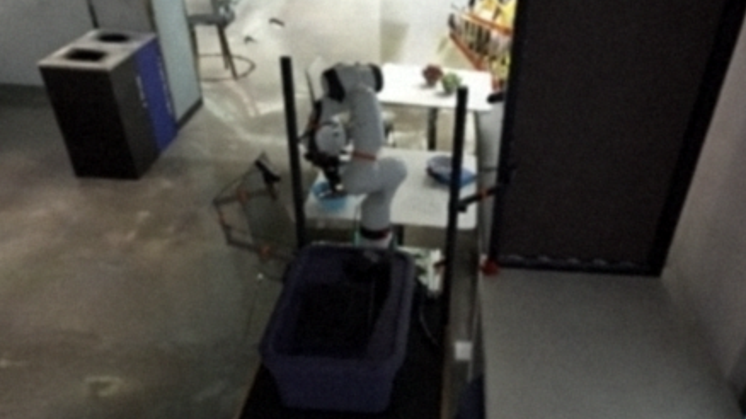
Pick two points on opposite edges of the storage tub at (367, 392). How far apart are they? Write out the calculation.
Physical size ≈ 32.1 cm
Edge pixels: (277, 387), (391, 389)
Apparent size = √((391 - 277)² + (389 - 387)²) = 114 px
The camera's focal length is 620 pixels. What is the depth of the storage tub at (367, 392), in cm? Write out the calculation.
Depth = focal length × physical size / apparent size = 620 × 32.1 / 114 = 174.6 cm
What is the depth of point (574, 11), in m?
1.775
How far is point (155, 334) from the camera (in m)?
3.079
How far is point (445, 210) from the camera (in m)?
2.792
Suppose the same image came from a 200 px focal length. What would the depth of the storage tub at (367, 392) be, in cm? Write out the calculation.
Depth = focal length × physical size / apparent size = 200 × 32.1 / 114 = 56.3 cm
